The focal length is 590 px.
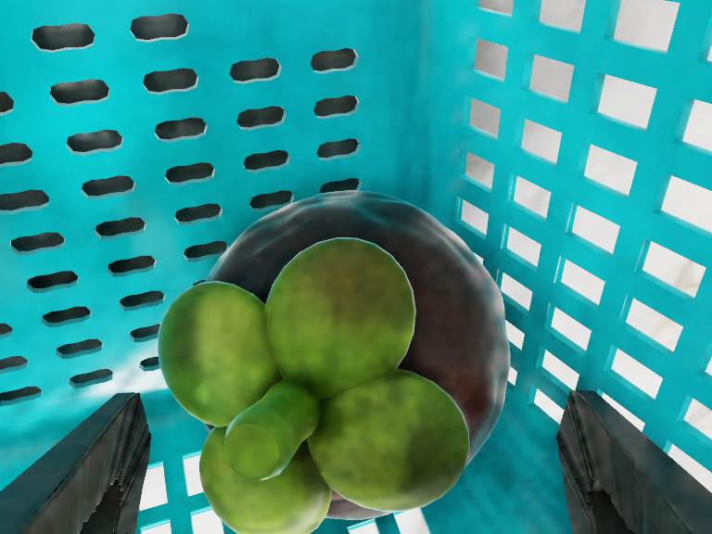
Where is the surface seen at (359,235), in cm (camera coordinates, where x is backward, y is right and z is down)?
(-9.1, 0.1, -0.5)

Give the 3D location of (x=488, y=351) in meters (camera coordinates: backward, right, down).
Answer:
(-0.093, 0.021, 0.013)

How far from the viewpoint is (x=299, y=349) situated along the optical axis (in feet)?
0.256

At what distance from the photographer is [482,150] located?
0.362 feet

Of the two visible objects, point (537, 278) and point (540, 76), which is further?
point (540, 76)

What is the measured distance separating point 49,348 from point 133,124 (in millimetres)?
53

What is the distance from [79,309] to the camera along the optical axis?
126mm

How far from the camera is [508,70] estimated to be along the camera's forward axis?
99mm

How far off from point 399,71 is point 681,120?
0.184ft

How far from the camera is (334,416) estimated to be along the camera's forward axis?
0.078 metres

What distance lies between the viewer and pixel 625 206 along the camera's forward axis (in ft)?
0.288

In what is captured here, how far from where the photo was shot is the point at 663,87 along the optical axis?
0.077 meters

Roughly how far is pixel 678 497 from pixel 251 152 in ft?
0.297

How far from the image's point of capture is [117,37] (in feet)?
0.321

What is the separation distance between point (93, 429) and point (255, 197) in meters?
0.056

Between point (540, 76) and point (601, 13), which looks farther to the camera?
point (540, 76)

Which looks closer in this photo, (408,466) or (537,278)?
(408,466)
